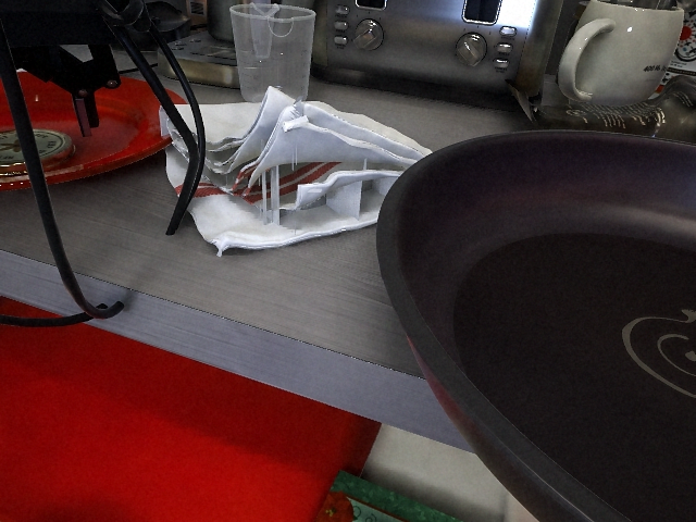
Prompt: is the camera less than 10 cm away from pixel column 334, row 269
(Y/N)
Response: N

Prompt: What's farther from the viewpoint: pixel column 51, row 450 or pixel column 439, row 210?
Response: pixel column 51, row 450

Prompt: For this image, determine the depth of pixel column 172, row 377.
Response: 42.2 cm

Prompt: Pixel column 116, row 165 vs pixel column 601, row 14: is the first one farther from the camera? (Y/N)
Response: N

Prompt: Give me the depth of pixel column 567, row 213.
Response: 33.1 cm

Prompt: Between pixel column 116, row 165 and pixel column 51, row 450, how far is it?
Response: 21.4 cm

